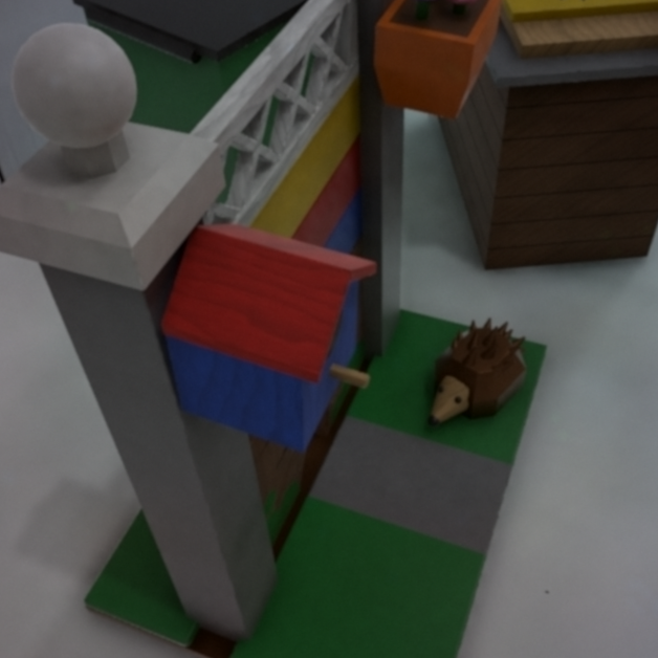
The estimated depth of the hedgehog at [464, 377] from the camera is 13.7 inches.
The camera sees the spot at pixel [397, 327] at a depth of 15.6 inches.
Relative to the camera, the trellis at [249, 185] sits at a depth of 8.8 inches.
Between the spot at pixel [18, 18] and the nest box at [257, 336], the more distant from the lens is the spot at pixel [18, 18].
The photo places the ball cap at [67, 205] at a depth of 5.9 inches.
